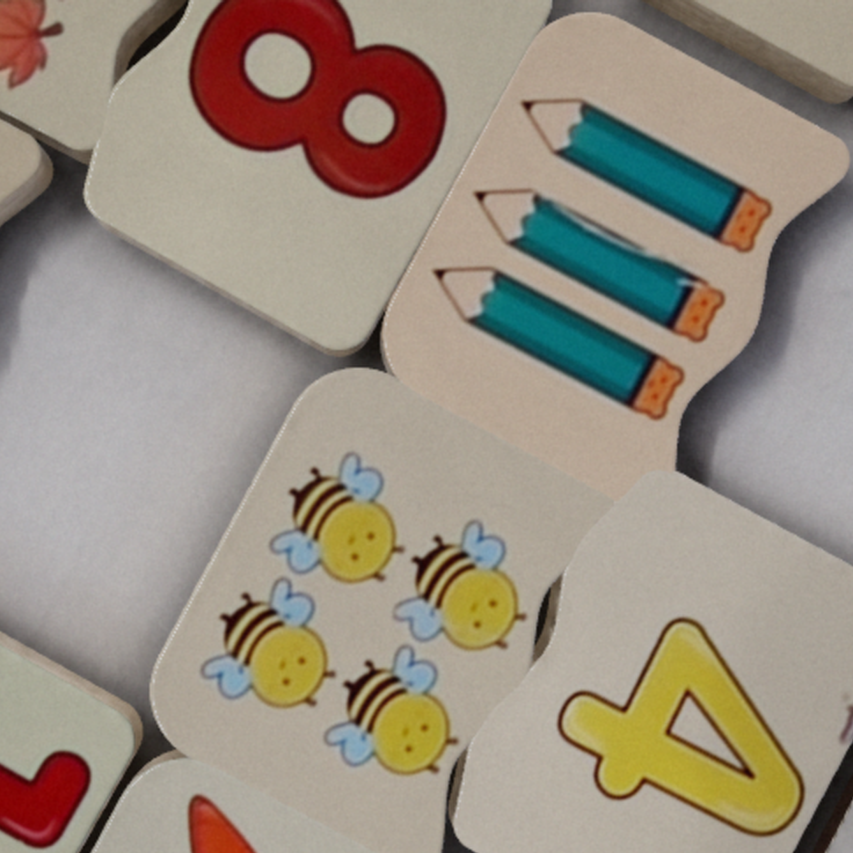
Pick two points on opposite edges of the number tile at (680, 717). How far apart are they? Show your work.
Real size ≈ 2.7 cm
Edge pixels: (538, 641), (824, 794)
Size in the image = sqrt((824 - 538)^2 + (794 - 641)^2) = 324 px
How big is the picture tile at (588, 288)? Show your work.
Real size ≈ 3.5 cm
Edge pixels: (505, 441), (710, 68)
Size in the image = sqrt((710 - 505)^2 + (441 - 68)^2) = 426 px
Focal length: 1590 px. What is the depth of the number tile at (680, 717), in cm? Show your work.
Distance from the camera = focal length * real size / size in the image = 1590 * 2.7 / 324 = 13.2 cm
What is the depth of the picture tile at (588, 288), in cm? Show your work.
Distance from the camera = focal length * real size / size in the image = 1590 * 3.5 / 426 = 13.1 cm
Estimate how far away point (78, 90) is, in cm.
13.0
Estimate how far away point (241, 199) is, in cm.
13.0
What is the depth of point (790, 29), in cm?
13.1
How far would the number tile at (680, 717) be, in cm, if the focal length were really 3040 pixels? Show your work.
Distance from the camera = focal length * real size / size in the image = 3040 * 2.7 / 324 = 25.3 cm
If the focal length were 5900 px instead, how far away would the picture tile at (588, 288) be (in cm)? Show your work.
Distance from the camera = focal length * real size / size in the image = 5900 * 3.5 / 426 = 48.5 cm
